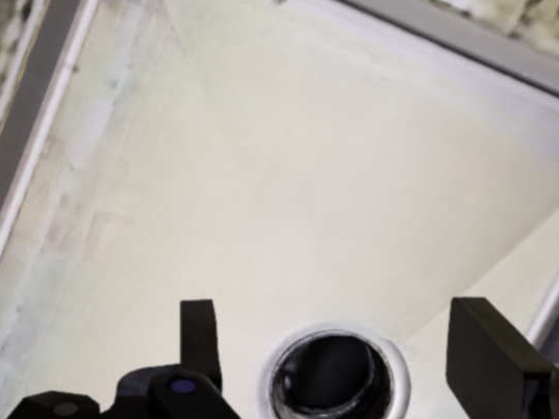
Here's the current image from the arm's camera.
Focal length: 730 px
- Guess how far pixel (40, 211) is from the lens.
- 48.5 cm.
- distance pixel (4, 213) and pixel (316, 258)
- 22.1 cm.
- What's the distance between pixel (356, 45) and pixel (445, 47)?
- 5.8 cm.
